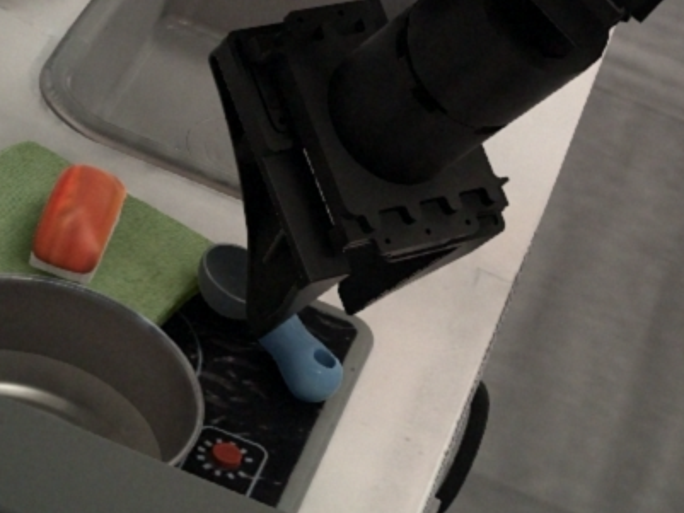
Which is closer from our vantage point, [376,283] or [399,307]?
[376,283]

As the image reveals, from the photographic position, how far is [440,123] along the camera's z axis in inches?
41.67

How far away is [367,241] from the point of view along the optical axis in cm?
109.5

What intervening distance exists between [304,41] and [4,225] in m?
0.17

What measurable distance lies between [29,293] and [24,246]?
79 millimetres

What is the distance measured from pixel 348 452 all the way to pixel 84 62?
0.875ft

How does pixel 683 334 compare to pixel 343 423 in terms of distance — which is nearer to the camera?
pixel 343 423

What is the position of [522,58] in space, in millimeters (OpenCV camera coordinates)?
(63, -69, 1015)

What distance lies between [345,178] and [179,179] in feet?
0.69

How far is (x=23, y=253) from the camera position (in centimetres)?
119.0

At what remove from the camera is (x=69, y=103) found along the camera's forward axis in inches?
51.02

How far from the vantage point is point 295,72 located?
1.09 m

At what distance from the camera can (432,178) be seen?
110.8cm

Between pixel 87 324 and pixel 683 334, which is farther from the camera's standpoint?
pixel 683 334

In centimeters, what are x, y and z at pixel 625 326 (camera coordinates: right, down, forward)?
(23.5, 5.8, 242.1)

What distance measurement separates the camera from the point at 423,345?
48.84 inches

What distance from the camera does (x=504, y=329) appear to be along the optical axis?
2.37 m
